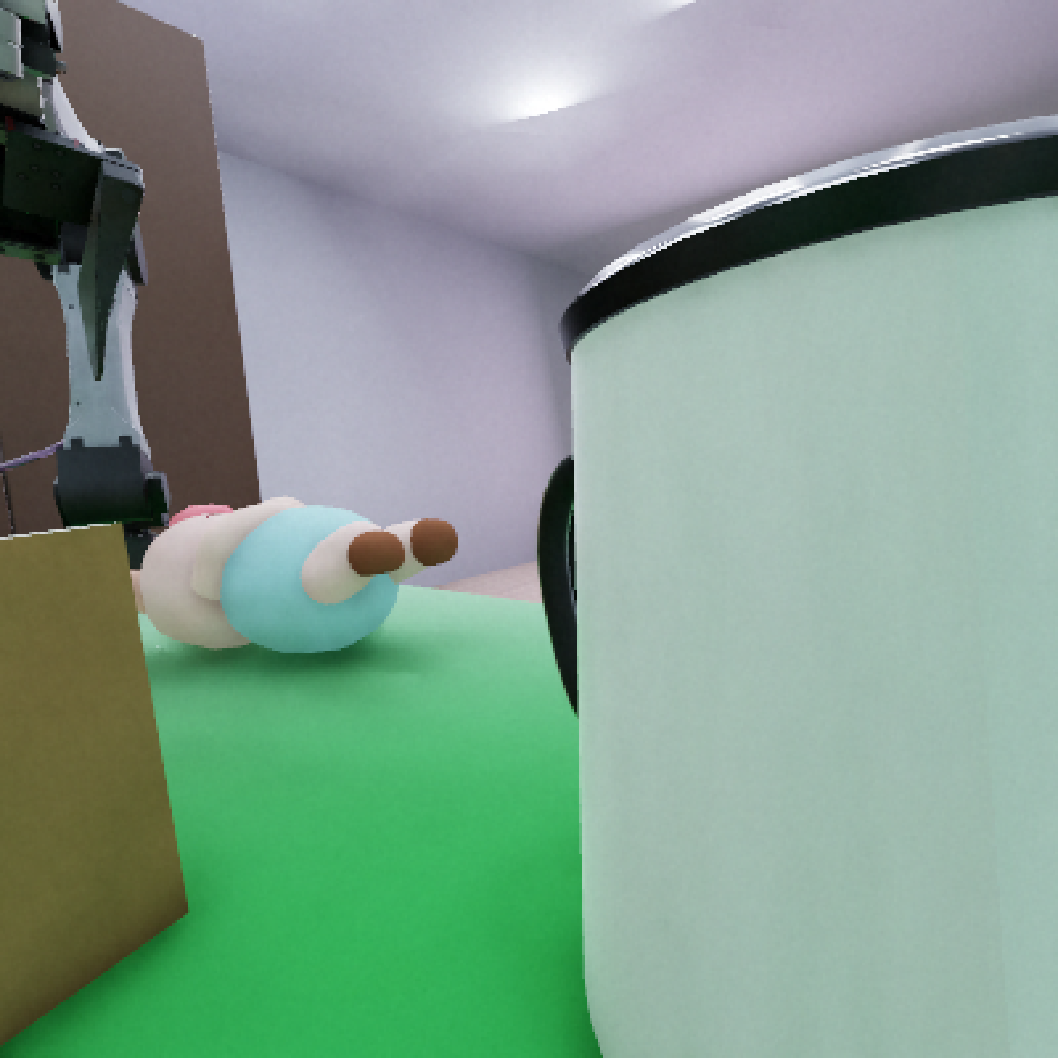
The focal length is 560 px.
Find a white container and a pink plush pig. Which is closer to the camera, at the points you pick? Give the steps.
White container: pixel (937, 710), depth ≈ 5.0 cm
Pink plush pig: pixel (249, 554), depth ≈ 30.8 cm
Comparison: 5.0 < 30.8
Closer to the camera: white container
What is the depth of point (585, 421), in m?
0.079
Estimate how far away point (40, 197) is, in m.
0.319
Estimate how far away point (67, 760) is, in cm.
10.8
